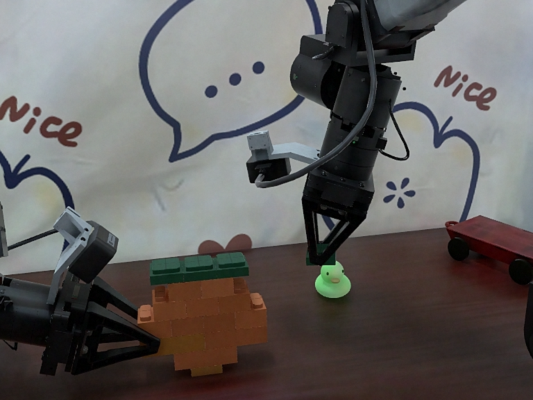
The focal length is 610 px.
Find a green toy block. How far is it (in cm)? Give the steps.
Location: (158, 273)
Opposite edges: (150, 272), (182, 269)
Apparent size = √((182 − 150)² + (272 − 269)²) = 32 px
Physical size ≈ 3.1 cm
Depth = focal length × physical size ÷ apparent size = 610 × 3.1 ÷ 32 = 59.1 cm
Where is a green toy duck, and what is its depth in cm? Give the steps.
Location: (330, 275)
Opposite edges: (316, 289), (344, 275)
Apparent size = √((344 − 316)² + (289 − 275)²) = 31 px
Physical size ≈ 4.0 cm
Depth = focal length × physical size ÷ apparent size = 610 × 4.0 ÷ 31 = 78.7 cm
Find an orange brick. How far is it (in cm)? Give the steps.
Location: (223, 284)
Opposite edges: (201, 289), (233, 285)
Apparent size = √((233 − 201)² + (289 − 285)²) = 32 px
Physical size ≈ 3.1 cm
Depth = focal length × physical size ÷ apparent size = 610 × 3.1 ÷ 32 = 59.1 cm
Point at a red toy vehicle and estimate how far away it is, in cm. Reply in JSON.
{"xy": [475, 236], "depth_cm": 83.6}
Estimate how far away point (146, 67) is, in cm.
77.8
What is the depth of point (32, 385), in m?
0.607
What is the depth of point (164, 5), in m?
0.753
